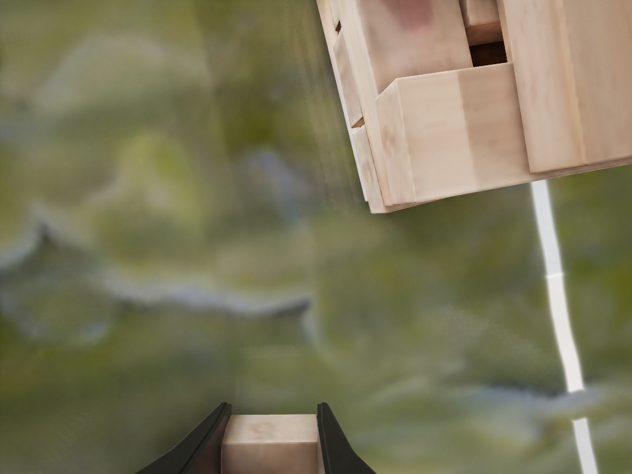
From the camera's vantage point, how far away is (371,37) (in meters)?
0.095

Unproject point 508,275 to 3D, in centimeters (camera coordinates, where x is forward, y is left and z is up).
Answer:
(15.1, -6.8, -1.4)

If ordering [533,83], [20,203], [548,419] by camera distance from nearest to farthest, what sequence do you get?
[533,83] < [20,203] < [548,419]

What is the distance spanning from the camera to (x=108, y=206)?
0.132 metres

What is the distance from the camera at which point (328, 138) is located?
140mm

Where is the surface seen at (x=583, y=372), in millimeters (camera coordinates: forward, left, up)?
(156, -98, -50)

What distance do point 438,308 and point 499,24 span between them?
89mm

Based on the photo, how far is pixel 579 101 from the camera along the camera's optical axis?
0.070 m

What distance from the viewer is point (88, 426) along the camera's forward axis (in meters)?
0.134

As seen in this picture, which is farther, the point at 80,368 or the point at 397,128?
the point at 80,368

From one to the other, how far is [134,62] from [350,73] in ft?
0.226

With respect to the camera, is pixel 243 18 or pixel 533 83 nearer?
pixel 533 83

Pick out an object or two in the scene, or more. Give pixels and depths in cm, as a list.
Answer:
- wooden block (479,116): 8.3 cm

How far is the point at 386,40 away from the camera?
9.5 centimetres

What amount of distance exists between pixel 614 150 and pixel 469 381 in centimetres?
10.3

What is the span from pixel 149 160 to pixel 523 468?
0.169 meters

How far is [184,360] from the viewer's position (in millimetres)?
137

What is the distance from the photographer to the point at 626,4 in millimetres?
70
